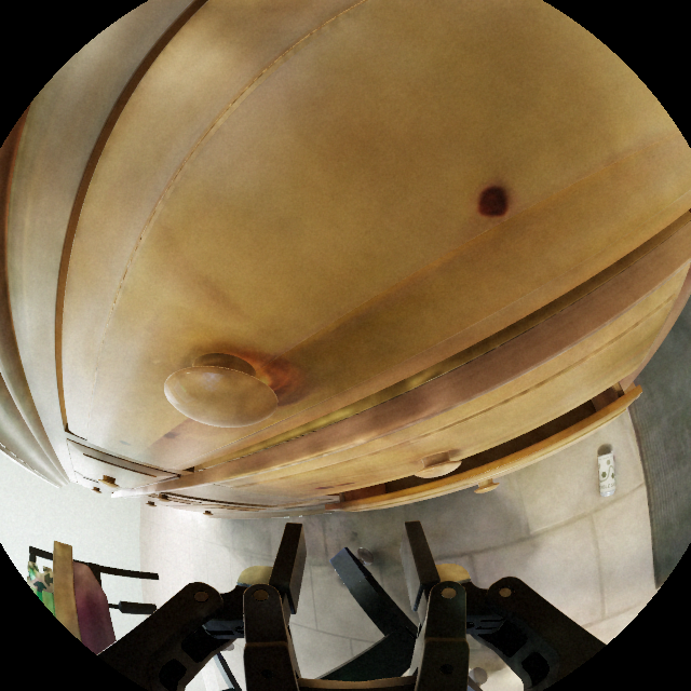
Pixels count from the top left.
Q: For the white cylindrical container at (604,474) and the surface at (363,646), whose distance to the camera is larger?
a) the white cylindrical container at (604,474)
b) the surface at (363,646)
A: b)
Q: The surface at (387,644): less than 10 centimeters from camera?
a) Yes
b) No
A: b)
Q: Which sits in front relative to the camera, the surface at (579,252) or the surface at (227,506)?
a) the surface at (579,252)
b) the surface at (227,506)
A: a)
